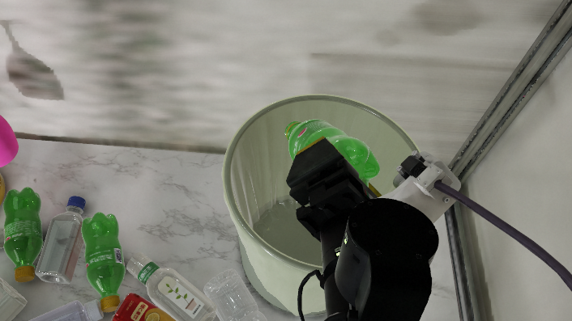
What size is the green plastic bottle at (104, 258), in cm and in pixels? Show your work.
Real size ≈ 14.6 cm
Endpoints: (98, 211), (109, 298)
Size in pixels = √((109 - 98)² + (298 - 211)²) = 88 px
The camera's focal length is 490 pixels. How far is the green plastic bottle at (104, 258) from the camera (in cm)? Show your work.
Depth = focal length · real size / size in pixels = 490 · 14.6 / 88 = 81.3 cm
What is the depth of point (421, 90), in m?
0.793
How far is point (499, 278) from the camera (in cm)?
81.0
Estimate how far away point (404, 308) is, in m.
0.298
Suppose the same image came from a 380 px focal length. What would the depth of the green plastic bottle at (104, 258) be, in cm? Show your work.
Depth = focal length · real size / size in pixels = 380 · 14.6 / 88 = 63.0 cm
